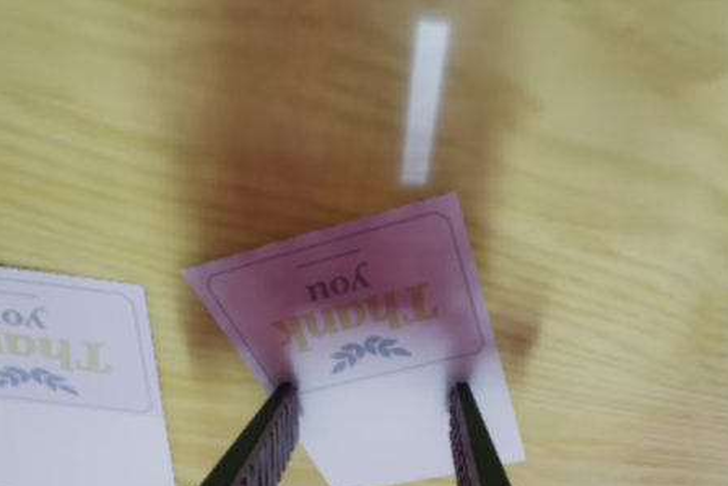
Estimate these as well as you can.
[INFO] point (662, 455) lateral offset from jaws: Right by 13.4 centimetres.
[INFO] end effector to point (662, 455) axial: 1.7 centimetres.
